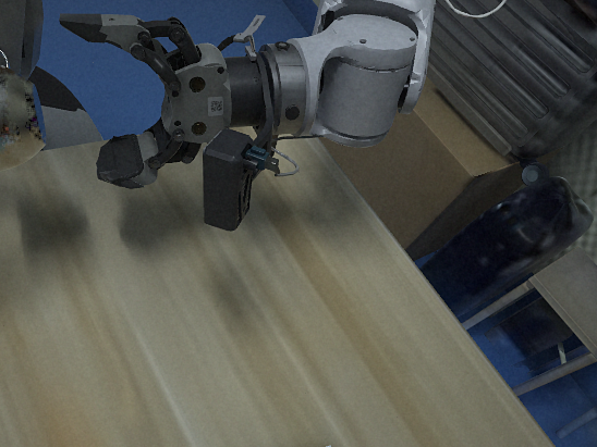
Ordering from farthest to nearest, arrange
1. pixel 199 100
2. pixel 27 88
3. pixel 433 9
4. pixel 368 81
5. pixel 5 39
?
pixel 5 39, pixel 433 9, pixel 368 81, pixel 199 100, pixel 27 88

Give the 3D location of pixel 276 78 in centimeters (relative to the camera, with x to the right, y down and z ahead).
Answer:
(-1.8, -11.6, 38.3)

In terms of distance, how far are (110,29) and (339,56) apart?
17.8cm

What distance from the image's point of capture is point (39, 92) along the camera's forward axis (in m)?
1.06

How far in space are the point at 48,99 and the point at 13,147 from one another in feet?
2.81

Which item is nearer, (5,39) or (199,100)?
(199,100)

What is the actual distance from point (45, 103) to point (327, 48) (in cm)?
89.3

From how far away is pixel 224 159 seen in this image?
0.997 feet

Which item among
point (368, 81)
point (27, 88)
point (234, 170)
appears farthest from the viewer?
point (368, 81)

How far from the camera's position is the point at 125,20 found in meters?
0.34

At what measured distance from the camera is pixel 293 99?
0.39 m

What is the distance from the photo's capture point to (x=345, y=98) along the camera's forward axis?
0.42 m

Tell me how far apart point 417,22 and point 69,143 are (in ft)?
2.75

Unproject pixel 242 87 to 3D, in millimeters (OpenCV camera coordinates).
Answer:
(-45, -108, 378)

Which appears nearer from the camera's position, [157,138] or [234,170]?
[234,170]

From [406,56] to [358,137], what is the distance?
0.08m

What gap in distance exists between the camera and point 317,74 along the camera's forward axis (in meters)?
0.39

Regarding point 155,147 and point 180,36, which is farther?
point 155,147

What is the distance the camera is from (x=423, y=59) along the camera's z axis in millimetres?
421

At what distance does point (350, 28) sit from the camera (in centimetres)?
40.1

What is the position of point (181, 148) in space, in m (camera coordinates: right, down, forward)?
(-0.105, -0.067, 0.417)

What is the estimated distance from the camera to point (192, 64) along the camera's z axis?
0.36 metres
